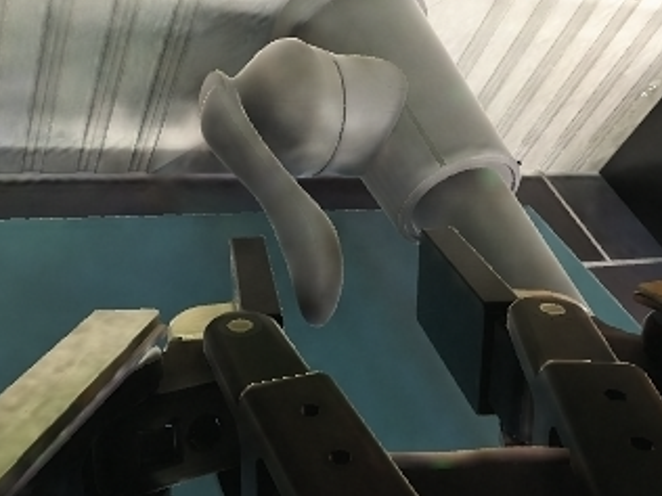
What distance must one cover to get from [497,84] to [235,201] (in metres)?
0.108

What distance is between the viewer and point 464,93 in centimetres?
21.1

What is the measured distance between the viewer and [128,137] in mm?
252

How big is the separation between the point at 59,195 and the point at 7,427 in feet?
0.550

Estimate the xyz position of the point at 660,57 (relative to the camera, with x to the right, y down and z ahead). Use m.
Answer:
(0.127, -0.076, 0.329)

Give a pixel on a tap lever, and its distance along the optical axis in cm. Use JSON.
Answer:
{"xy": [283, 114], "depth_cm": 19.0}

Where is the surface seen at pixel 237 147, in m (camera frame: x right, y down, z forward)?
(-0.022, -0.023, 0.182)

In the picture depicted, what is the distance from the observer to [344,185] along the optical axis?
0.305 metres

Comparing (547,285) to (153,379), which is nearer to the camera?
(153,379)

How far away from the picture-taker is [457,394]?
0.681ft

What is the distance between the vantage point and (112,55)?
0.734 ft

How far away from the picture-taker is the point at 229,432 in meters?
0.123

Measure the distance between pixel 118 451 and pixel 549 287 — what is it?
0.343 ft

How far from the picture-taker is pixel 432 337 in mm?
169

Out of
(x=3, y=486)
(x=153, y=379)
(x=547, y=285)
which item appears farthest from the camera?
(x=547, y=285)

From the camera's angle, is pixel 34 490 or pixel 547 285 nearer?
pixel 34 490

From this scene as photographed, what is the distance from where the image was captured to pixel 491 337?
14.1 cm
